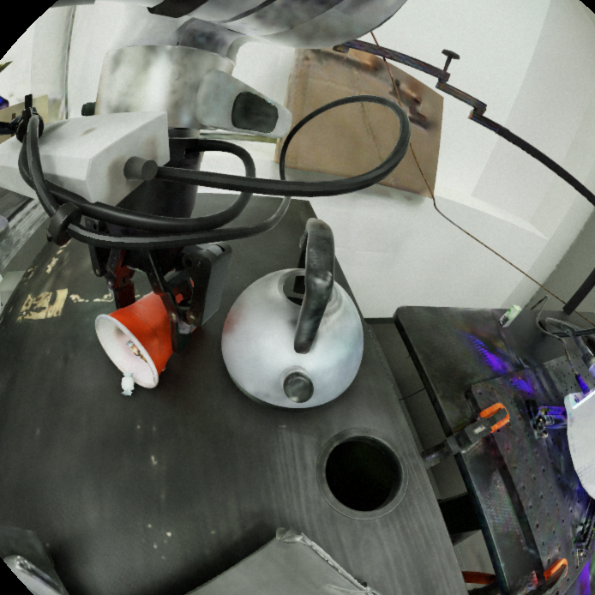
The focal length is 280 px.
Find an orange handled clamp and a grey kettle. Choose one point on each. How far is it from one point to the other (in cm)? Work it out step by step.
Orange handled clamp: at (467, 576), depth ≈ 21.3 cm
Grey kettle: at (299, 344), depth ≈ 19.3 cm
Offset across the image ≈ 40.5 cm
Depth offset = 21.3 - 19.3 = 2.0 cm
Straight-line distance = √(offset across the image² + depth offset²) = √(40.5² + 2.0²) = 40.5 cm
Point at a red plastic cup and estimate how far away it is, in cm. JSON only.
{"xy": [147, 333], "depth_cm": 18.7}
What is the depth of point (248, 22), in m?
0.06
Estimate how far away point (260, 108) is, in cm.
13.5
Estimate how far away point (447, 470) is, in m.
0.95
